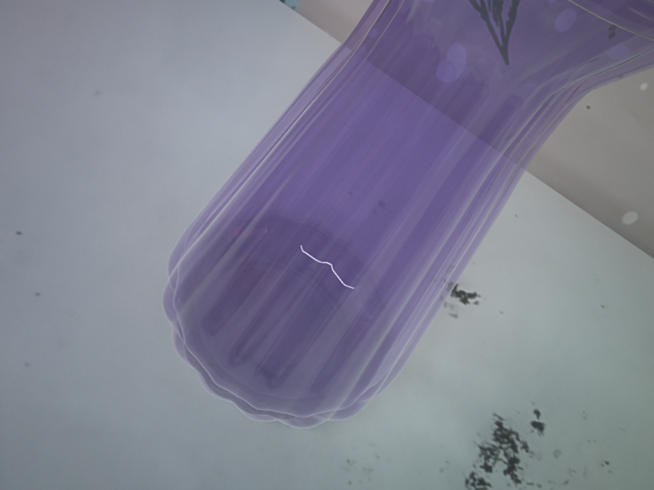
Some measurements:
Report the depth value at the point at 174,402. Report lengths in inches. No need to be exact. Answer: I'd say 11 in.
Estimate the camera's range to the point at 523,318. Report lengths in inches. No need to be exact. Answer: It's roughly 16 in from the lens.
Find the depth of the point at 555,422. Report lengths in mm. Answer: 368 mm, roughly.
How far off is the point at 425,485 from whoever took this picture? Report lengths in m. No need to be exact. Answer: 0.32 m.
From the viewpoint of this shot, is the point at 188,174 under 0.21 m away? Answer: No.
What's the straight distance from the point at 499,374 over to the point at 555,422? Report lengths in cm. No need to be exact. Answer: It comes to 4 cm.
